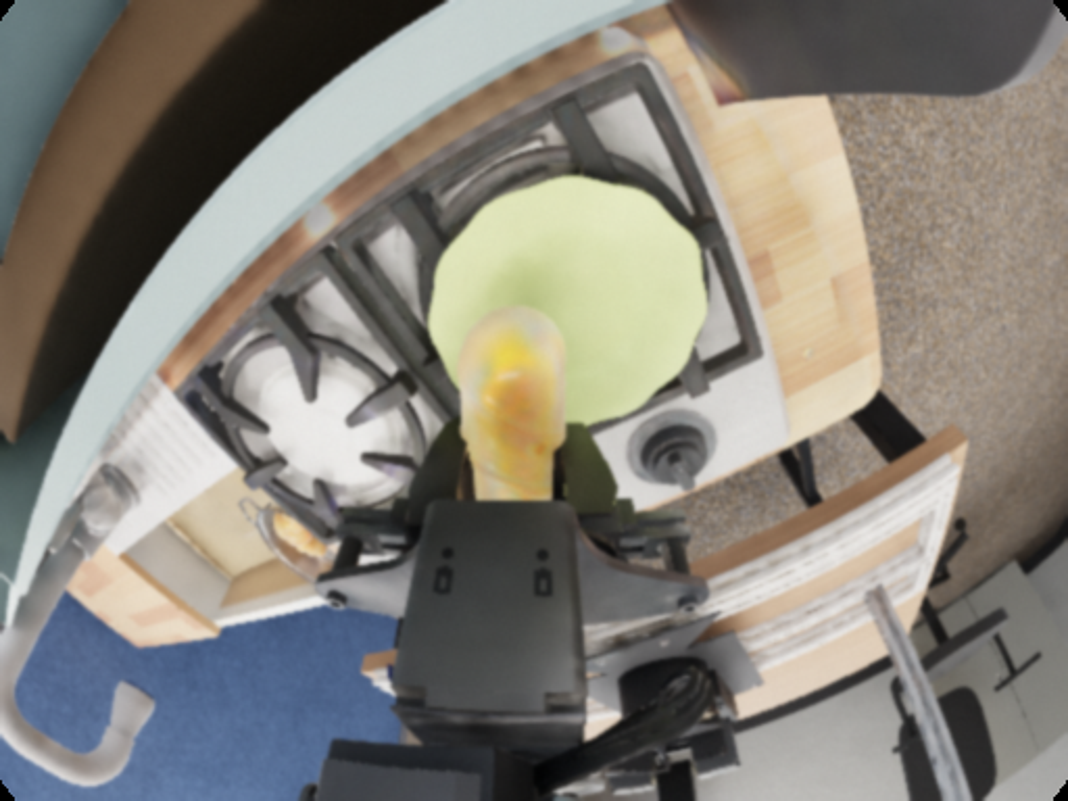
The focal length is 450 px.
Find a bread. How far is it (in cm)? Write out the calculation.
Position in the image: (499, 391)
Edge pixels: (461, 403), (565, 403)
Span in the image = 565 - 461 = 104 px
True span ~ 2.9 cm
Distance from the camera = focal length * true span / span in the image = 450 * 2.9 / 104 = 12.5 cm
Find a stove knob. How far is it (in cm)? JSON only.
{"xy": [687, 445], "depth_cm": 21.1}
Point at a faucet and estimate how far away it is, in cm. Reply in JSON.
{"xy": [134, 712], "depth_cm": 19.1}
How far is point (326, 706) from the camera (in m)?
0.86
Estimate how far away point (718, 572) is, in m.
0.33
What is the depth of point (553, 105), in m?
0.13
